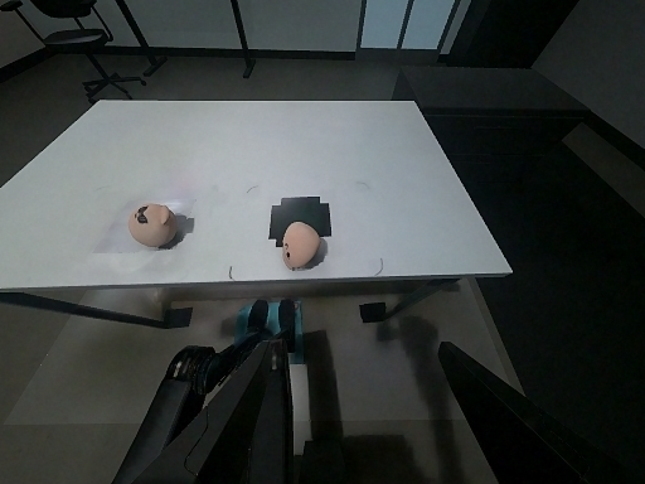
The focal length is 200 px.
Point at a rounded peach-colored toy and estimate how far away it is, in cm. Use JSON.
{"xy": [305, 240], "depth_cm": 37.3}
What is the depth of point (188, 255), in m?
0.439
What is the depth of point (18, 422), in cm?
83.6
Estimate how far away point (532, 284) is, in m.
1.197
